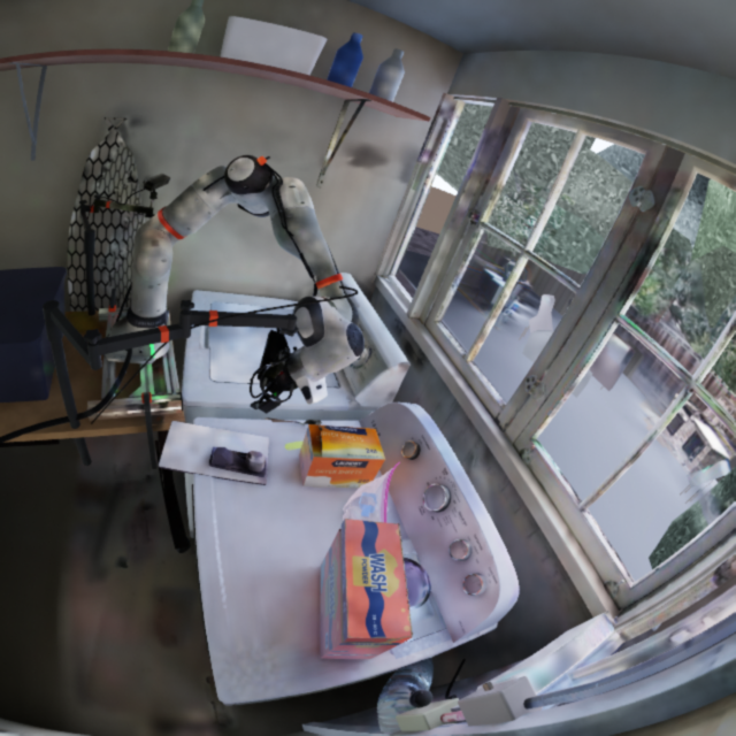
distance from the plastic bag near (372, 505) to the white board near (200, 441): 46.4cm
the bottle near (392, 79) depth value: 104.2cm
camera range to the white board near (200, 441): 86.9cm
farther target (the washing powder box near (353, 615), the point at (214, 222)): the point at (214, 222)
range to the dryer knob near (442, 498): 82.3cm
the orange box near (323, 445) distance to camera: 83.6cm
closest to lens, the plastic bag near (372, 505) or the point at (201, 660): the plastic bag near (372, 505)
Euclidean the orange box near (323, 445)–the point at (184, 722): 128.6cm
